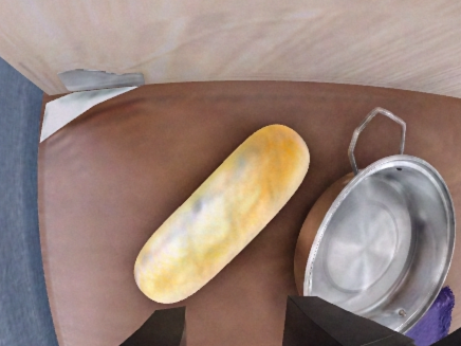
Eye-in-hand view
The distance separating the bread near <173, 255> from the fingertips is 4.3 cm.
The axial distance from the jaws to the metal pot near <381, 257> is 5.4 cm.
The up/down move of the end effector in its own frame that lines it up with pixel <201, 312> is 2.2 cm down.
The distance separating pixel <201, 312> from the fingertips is 5.9 cm.
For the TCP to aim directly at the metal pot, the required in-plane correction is 9.5 cm right and 0.0 cm up.
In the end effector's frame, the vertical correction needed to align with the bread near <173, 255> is 1.9 cm up.
